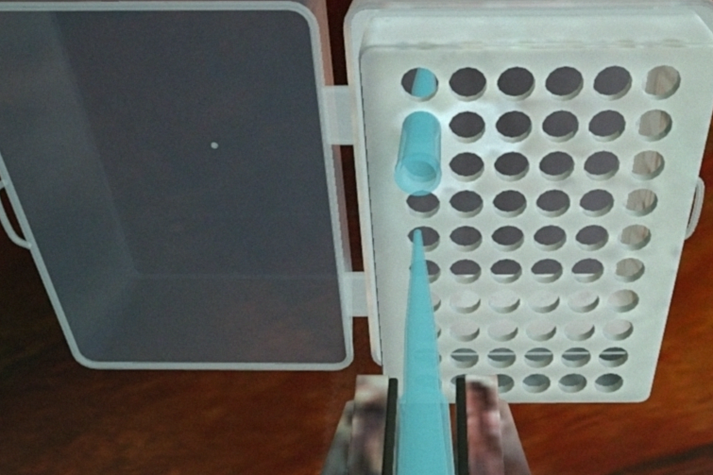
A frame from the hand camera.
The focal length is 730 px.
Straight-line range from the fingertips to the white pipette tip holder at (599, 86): 129 millimetres.
